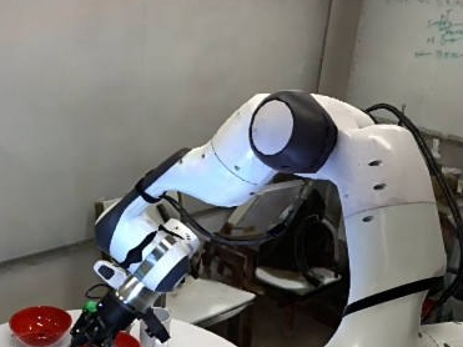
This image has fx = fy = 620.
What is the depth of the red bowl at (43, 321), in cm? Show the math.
Actual size ≈ 15.4 cm
Opposite edges: (10, 327), (69, 327)
Size in the image = 69 - 10 = 59 px
Depth = focal length × actual size / size in the image = 620 × 15.4 / 59 = 161.8 cm
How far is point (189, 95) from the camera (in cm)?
283.6
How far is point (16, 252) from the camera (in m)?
2.457
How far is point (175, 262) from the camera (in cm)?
105.5
